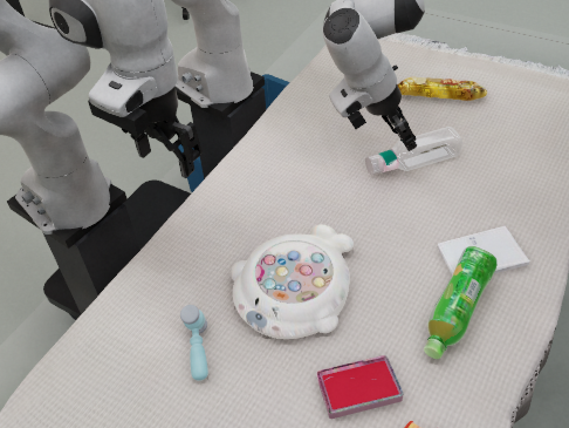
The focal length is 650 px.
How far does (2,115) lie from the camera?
3.522 ft

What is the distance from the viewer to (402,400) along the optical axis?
107.8 cm

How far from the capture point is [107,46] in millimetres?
858

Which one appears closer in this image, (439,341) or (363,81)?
(439,341)

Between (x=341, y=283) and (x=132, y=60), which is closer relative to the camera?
(x=132, y=60)

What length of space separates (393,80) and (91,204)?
0.659 meters

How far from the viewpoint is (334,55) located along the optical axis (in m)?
1.155

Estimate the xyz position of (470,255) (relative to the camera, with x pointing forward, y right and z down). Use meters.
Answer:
(1.182, 0.330, 0.072)

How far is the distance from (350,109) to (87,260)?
2.113 ft

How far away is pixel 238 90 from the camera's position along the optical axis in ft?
5.239

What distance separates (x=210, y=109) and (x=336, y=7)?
513mm

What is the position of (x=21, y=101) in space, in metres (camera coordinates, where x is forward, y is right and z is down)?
(1.088, -0.452, -0.193)

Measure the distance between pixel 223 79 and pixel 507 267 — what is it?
77.8cm

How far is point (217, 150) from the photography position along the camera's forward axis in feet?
5.690

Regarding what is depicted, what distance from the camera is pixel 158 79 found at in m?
0.878

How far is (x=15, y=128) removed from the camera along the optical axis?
1.113m

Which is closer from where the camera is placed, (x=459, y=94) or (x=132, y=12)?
(x=132, y=12)

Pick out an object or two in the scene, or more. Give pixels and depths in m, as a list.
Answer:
- green drink bottle (473, 279): 1.154 m
- blue toy hammer (197, 350): 1.122 m
- clear empty plastic bottle (417, 157): 1.406 m
- red ink pad case (365, 386): 1.078 m
- golden snack bag (436, 87): 1.583 m
